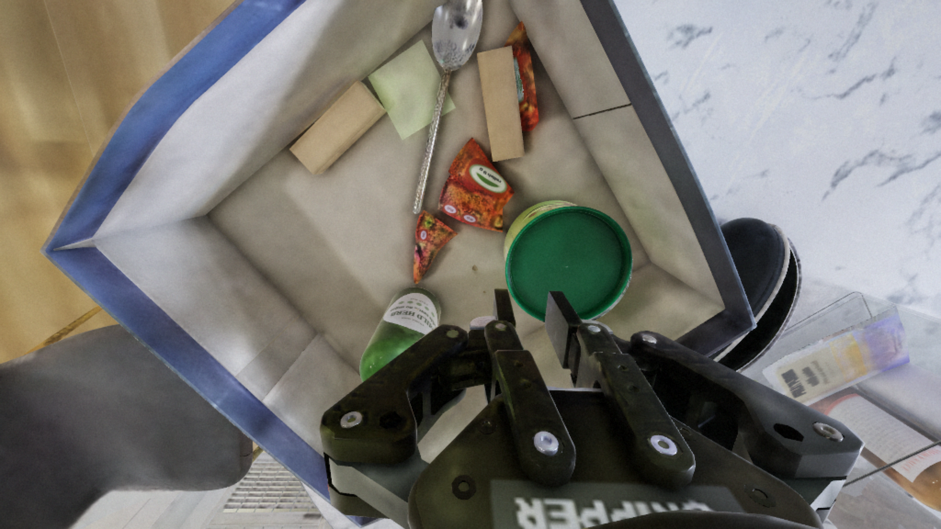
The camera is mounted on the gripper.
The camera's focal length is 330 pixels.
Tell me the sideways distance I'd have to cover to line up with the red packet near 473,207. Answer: left: 1.0 inches
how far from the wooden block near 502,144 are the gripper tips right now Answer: ~5.6 inches
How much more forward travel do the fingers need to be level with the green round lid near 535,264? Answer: ~2.5 inches
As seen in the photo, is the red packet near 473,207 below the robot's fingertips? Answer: no
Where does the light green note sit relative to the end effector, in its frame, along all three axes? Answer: left: 3.0 inches, then up: 5.3 inches, then forward: 5.0 inches
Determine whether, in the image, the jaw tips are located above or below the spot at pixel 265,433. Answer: above
